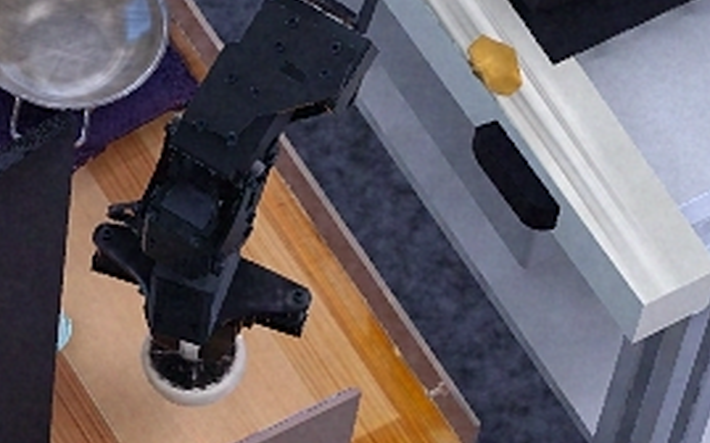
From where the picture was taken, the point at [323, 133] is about 3.13 meters away.
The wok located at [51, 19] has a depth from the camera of 2.51 meters.
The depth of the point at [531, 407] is 3.05 meters.
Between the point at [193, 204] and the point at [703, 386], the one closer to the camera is the point at [193, 204].
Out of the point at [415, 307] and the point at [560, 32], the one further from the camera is the point at [415, 307].
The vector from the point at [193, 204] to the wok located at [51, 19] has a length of 0.32 meters.
